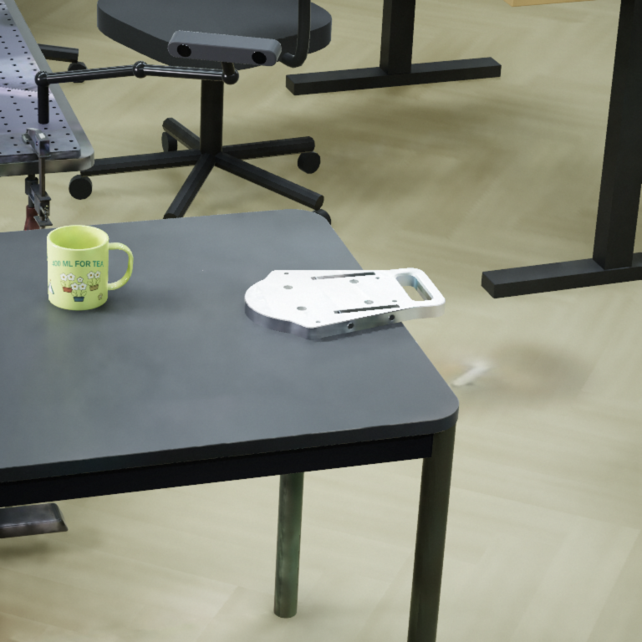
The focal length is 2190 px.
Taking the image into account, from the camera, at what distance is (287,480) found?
141.52 inches

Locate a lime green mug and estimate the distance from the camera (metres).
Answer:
[73, 244], 3.116 metres

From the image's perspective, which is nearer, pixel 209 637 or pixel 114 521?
pixel 209 637

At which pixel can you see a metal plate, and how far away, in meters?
(288, 299), 3.095 meters

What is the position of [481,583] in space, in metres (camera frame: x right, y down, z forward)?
(0.282, 0.460, 3.838)

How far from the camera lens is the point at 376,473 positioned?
4.16 m

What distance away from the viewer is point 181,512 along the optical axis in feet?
13.13

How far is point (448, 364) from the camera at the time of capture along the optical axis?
4572 mm

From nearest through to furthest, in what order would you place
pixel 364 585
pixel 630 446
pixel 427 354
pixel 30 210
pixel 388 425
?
pixel 388 425
pixel 30 210
pixel 364 585
pixel 630 446
pixel 427 354

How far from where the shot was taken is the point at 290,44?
494.1cm

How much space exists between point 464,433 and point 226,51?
1240 mm

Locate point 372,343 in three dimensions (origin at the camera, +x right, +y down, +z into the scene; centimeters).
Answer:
(7.1, 3.1, 302.9)

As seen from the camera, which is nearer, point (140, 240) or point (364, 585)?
point (140, 240)

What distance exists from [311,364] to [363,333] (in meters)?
0.12

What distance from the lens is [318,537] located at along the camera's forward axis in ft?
12.95

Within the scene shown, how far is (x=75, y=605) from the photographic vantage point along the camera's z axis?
3.72 meters

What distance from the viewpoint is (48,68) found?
382.4 centimetres

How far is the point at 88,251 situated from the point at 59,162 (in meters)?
0.46

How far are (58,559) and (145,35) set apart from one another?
150.6 centimetres
